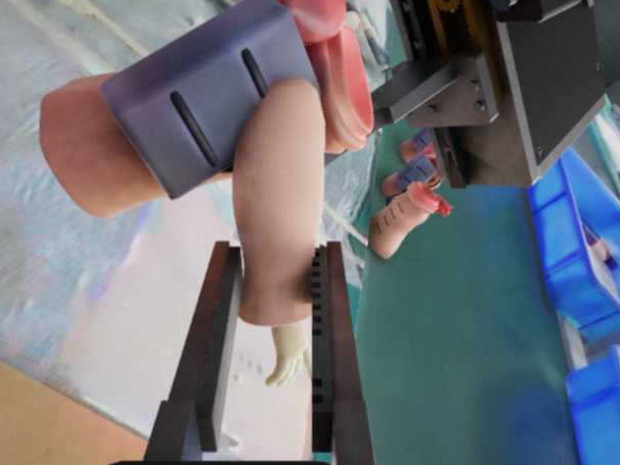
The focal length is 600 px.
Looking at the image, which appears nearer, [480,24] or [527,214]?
[480,24]

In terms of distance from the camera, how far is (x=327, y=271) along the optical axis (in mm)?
146

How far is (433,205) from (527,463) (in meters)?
0.273

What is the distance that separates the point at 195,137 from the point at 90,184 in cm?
3.4

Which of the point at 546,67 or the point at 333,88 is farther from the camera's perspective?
the point at 546,67

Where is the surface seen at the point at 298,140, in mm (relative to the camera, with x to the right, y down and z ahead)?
(-3, -21, 134)

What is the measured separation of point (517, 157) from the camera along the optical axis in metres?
0.237

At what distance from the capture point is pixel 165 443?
0.331ft

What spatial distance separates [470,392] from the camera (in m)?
0.595

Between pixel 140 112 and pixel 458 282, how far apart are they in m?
0.622

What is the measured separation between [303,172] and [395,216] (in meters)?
0.459

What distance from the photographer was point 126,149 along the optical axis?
0.147 meters

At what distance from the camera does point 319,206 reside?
0.146 metres

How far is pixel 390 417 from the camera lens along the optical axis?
0.489 m

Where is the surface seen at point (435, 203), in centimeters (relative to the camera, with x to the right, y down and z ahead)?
(12.1, -2.8, 57.9)

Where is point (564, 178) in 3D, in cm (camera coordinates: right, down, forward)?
(41.2, -8.7, 97.9)

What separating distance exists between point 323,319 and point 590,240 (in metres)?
1.119

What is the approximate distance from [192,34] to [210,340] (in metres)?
0.066

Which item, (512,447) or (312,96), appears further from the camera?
(512,447)

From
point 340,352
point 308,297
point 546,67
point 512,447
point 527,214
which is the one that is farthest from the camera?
point 527,214

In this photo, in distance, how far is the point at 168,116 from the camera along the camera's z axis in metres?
0.126

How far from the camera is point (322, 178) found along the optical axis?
0.472 feet

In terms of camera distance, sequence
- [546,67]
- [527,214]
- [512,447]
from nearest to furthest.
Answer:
1. [546,67]
2. [512,447]
3. [527,214]
